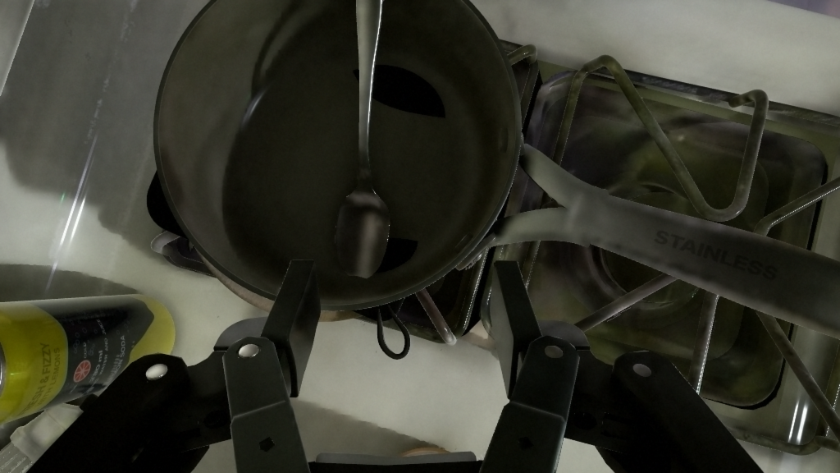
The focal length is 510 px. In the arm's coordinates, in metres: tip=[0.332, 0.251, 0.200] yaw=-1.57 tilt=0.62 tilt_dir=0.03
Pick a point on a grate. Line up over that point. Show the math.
Grate: at (614, 68)
Spot straight below the gripper: (418, 276)
Gap right in the image ≈ 0.125 m
Gap up in the image ≈ 0.131 m
Image right, in the arm's axes = (cos(yaw), sin(yaw)) = (cos(-1.57), sin(-1.57)) = (0.001, -1.000)
Image up, in the arm's axes = (-sin(yaw), cos(yaw)) = (1.000, 0.001)
Move = gap right × image right + gap up × image up = 0.125 × (0.001, -1.000) + 0.131 × (1.000, 0.001) = (0.131, -0.125) m
Goal = tip + move = (0.332, 0.251) + (0.131, -0.125) = (0.463, 0.126) m
Length of the move = √(0.131² + (-0.125)²) = 0.181 m
Lined up before moving (within 0.02 m)? 0.181 ≥ 0.02, so no
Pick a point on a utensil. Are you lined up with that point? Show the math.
Utensil: at (362, 226)
Spot straight below the gripper: (418, 276)
Gap right in the image ≈ -0.032 m
Gap up in the image ≈ 0.029 m
Image right, in the arm's axes = (cos(yaw), sin(yaw)) = (cos(-1.57), sin(-1.57)) = (0.001, -1.000)
Image up, in the arm's axes = (-sin(yaw), cos(yaw)) = (1.000, 0.001)
Move = gap right × image right + gap up × image up = -0.032 × (0.001, -1.000) + 0.029 × (1.000, 0.001) = (0.029, 0.032) m
Goal = tip + move = (0.332, 0.251) + (0.029, 0.032) = (0.361, 0.283) m
Length of the move = √(0.029² + 0.032²) = 0.043 m
Lined up (within 0.02 m)? 0.043 ≥ 0.02, so no
